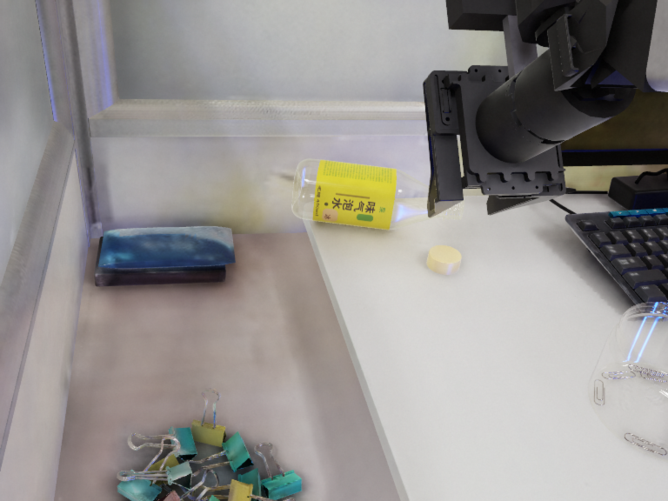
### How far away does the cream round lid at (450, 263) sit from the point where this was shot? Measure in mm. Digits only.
598

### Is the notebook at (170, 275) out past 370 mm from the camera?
Yes.

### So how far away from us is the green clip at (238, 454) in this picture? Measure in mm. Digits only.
466

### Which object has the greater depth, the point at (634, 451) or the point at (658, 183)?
point at (658, 183)

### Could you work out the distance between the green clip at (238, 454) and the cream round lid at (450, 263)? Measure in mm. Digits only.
262

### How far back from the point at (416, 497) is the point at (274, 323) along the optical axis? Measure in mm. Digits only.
205

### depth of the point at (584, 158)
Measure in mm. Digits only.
650

